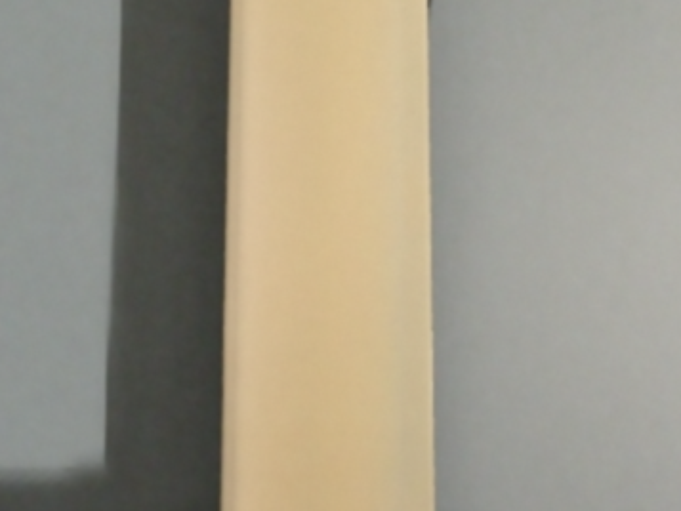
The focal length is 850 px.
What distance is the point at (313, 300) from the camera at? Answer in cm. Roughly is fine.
10 cm
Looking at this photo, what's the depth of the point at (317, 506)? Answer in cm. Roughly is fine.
9 cm
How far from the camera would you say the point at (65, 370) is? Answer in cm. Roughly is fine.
14 cm
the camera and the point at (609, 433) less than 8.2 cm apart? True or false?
false
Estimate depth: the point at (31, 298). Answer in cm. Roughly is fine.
14 cm
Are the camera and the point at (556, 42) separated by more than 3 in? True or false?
true
